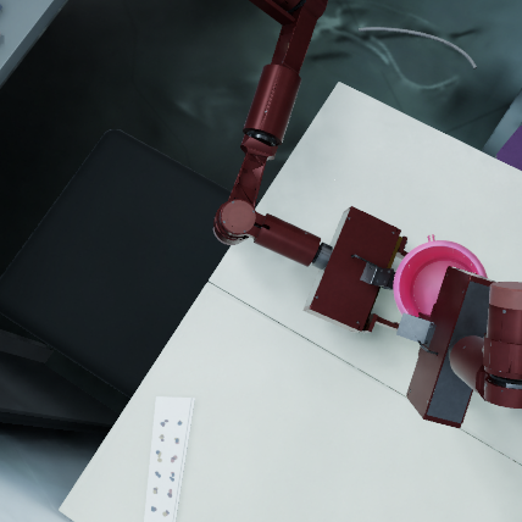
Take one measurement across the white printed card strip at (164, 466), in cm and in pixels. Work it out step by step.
Real size ≈ 5.5 cm
Edge pixels: (149, 464), (184, 470)
Apparent size = √((184 - 149)² + (470 - 464)²) = 36 px
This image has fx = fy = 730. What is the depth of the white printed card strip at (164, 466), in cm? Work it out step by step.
Depth = focal length · real size / apparent size = 730 · 5.5 / 36 = 111.5 cm
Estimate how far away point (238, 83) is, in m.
2.075
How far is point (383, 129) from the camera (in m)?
1.208
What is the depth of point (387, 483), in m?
1.054
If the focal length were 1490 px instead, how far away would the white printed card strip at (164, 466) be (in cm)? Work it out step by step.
Depth = focal length · real size / apparent size = 1490 · 5.5 / 36 = 227.6 cm
